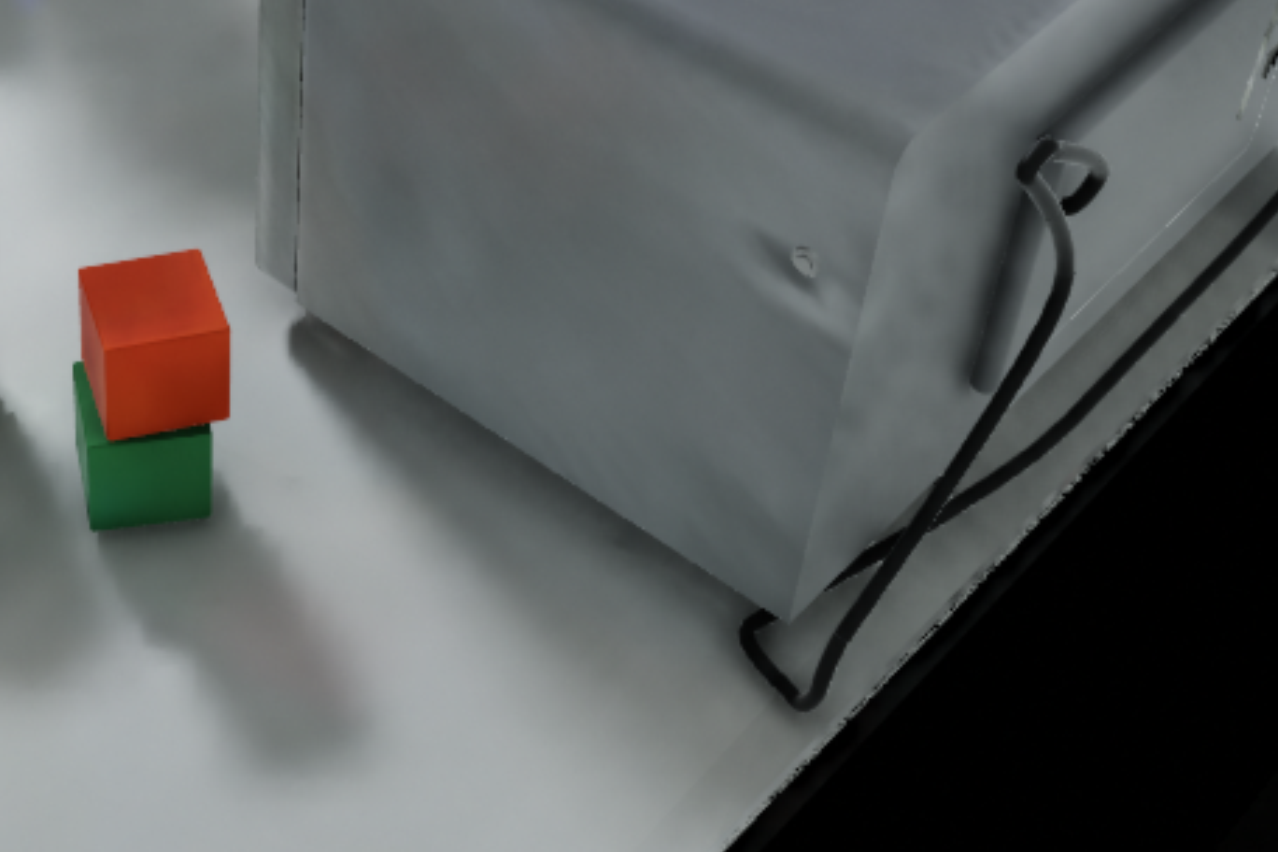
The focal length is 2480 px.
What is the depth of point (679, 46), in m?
0.837
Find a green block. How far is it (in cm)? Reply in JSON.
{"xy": [144, 466], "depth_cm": 97.2}
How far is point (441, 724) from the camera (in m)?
0.927
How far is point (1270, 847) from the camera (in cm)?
196.7
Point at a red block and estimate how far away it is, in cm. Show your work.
Location: (133, 371)
Endpoints: (141, 257), (170, 431)
Size in the image = √((170 - 141)² + (431 - 257)²) = 176 px
Physical size ≈ 6.8 cm
Depth = focal length × physical size / size in the image = 2480 × 6.8 / 176 = 95.8 cm
